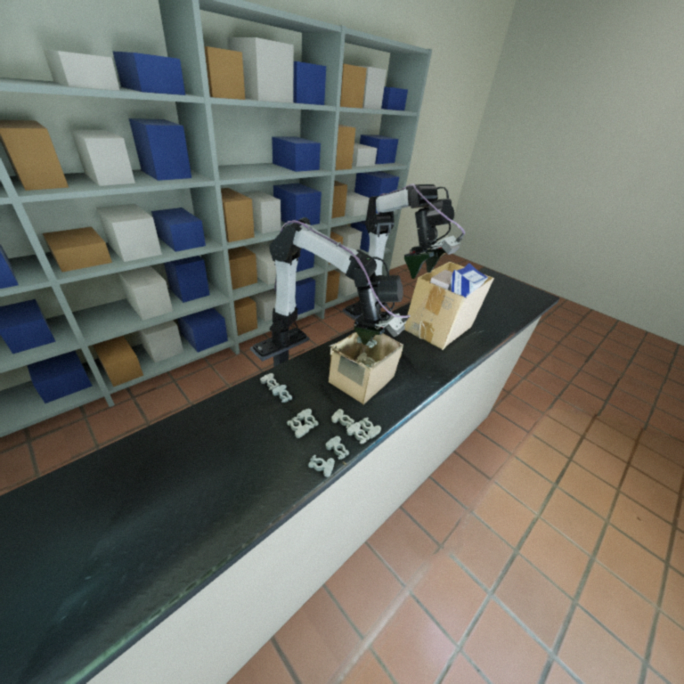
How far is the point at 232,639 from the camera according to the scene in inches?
40.91

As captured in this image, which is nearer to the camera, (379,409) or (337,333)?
(379,409)

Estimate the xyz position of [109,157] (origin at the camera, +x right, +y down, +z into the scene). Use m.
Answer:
(-1.121, -0.889, 1.614)

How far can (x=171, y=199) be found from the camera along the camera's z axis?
85.35 inches

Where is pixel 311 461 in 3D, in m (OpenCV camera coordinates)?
(-0.079, 0.307, 0.859)

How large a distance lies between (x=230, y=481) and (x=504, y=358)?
1.497m

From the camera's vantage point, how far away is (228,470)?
0.834 meters

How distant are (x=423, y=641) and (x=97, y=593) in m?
1.328

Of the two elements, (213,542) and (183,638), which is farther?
(183,638)

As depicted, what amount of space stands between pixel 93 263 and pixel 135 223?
303 mm

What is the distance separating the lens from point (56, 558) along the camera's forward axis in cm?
65.5

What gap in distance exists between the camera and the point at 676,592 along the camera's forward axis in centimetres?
159.9

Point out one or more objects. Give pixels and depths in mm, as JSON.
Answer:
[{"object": "small brown cardboard box", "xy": [360, 382], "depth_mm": 1011}]

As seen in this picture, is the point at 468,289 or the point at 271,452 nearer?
the point at 271,452

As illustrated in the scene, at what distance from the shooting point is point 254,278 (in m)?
2.583

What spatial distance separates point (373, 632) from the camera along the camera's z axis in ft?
4.530

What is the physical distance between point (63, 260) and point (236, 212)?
3.142 feet

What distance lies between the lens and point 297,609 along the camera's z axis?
141.4cm
